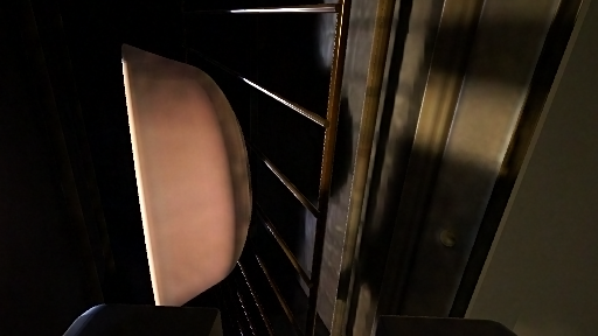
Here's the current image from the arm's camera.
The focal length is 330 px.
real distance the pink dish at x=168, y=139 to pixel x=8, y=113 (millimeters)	97
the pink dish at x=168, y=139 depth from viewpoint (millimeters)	104
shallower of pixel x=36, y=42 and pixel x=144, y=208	pixel x=144, y=208
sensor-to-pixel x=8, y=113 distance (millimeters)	146
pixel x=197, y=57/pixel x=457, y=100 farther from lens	pixel x=197, y=57
